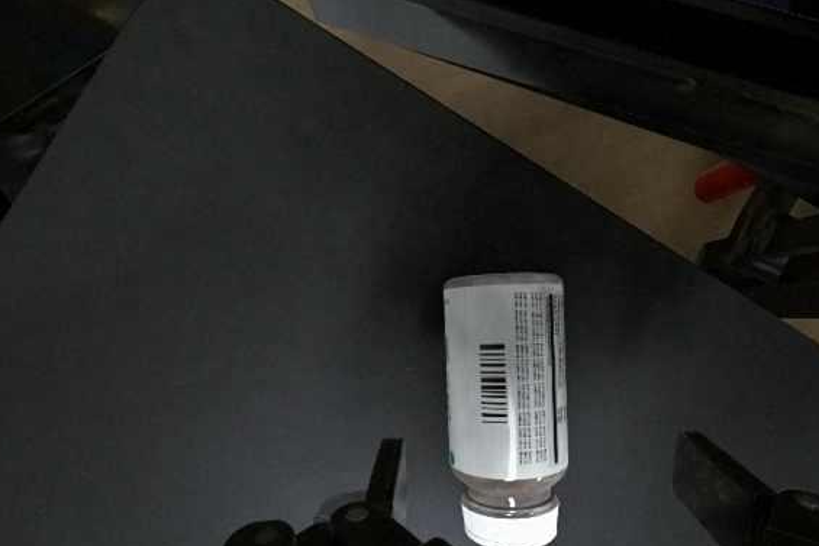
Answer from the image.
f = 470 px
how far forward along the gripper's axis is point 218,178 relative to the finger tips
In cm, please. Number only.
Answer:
8.4
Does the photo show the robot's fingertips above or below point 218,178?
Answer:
below
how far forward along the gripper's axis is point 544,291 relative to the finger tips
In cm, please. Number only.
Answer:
2.6
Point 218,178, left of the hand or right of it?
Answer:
left
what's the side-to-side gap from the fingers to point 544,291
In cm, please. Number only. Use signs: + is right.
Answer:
+0.8
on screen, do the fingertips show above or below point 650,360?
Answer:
below
